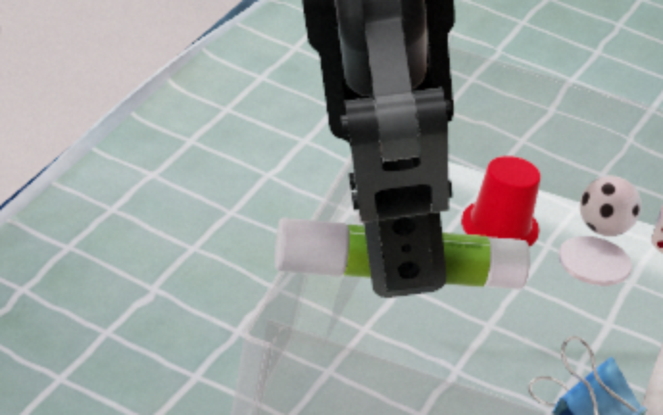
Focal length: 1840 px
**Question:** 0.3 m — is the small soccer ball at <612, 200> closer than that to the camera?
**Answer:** no

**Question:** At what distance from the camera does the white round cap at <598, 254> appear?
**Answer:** 0.731 m

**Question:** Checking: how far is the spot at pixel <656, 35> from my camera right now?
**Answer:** 1.146 m

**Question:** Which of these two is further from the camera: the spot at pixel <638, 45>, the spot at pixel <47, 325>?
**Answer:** the spot at pixel <638, 45>

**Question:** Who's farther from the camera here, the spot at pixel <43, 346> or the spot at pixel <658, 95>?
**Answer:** the spot at pixel <658, 95>

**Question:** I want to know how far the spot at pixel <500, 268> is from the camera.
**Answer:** 0.553 m

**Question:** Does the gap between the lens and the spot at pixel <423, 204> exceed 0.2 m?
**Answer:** yes

